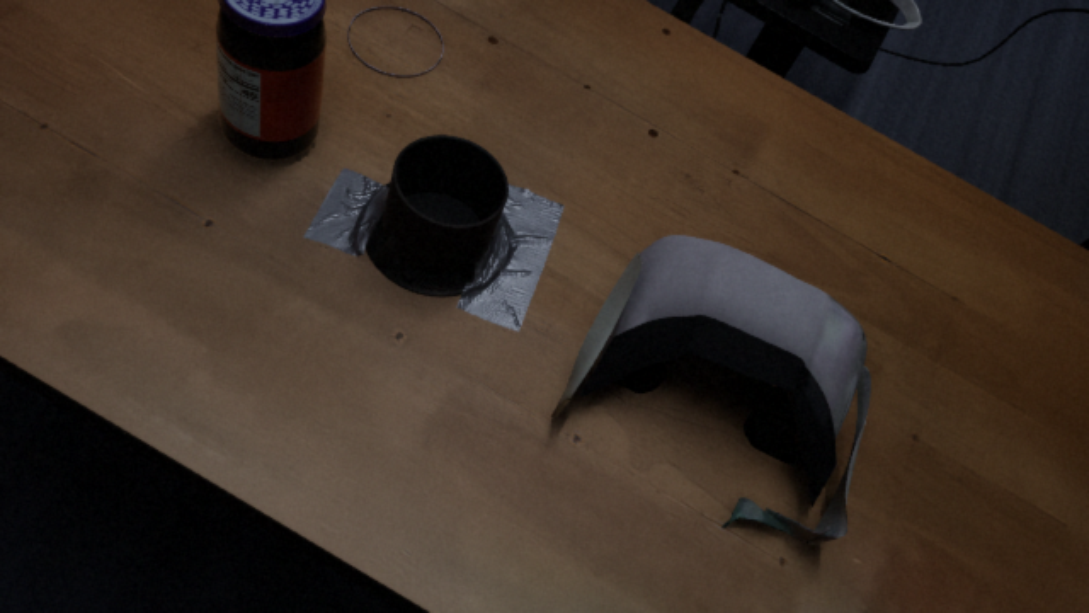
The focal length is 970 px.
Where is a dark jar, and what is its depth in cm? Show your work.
Position in the image: (257, 75)
Edge pixels: (218, 81), (322, 89)
Size in the image = sqrt((322 - 218)**2 + (89 - 81)**2) = 104 px
Physical size ~ 6.9 cm
Depth = focal length * physical size / size in the image = 970 * 6.9 / 104 = 64.4 cm
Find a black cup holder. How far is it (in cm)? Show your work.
Position in the image: (477, 247)
Edge pixels: (344, 168), (542, 267)
Size in the image = sqrt((542 - 344)**2 + (267 - 168)**2) = 221 px
Physical size ~ 16.5 cm
Depth = focal length * physical size / size in the image = 970 * 16.5 / 221 = 72.4 cm
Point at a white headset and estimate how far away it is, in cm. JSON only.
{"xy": [727, 314], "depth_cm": 64.3}
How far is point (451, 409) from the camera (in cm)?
64.0
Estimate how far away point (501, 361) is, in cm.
66.9
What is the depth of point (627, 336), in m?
0.651
